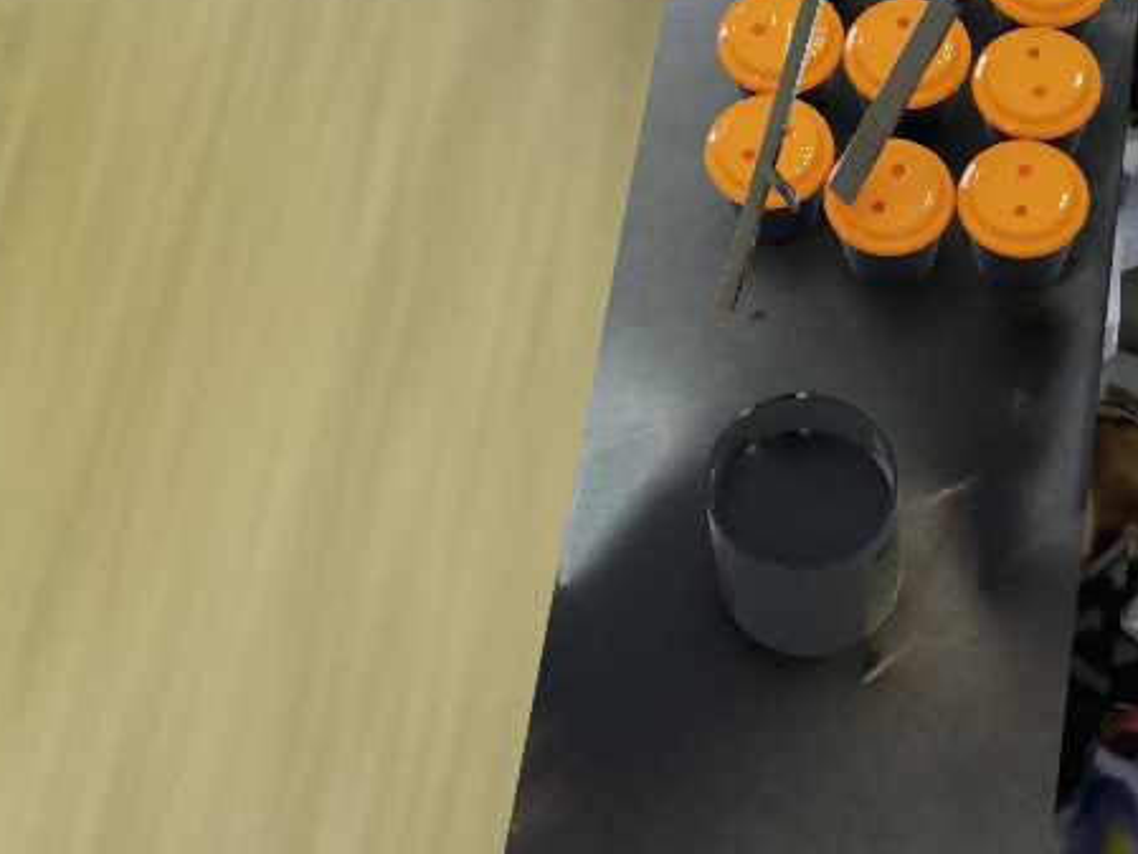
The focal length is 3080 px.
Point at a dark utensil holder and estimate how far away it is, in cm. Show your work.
Location: (809, 576)
Opposite edges: (709, 527), (899, 521)
Size in pixels = sqrt((899 - 709)^2 + (527 - 521)^2) = 190 px
True size: about 12.1 cm
Distance from the camera = focal length * true size / size in pixels = 3080 * 12.1 / 190 = 196.1 cm
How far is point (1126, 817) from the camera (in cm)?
226.9
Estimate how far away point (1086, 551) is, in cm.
240.0
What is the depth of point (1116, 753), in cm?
230.0
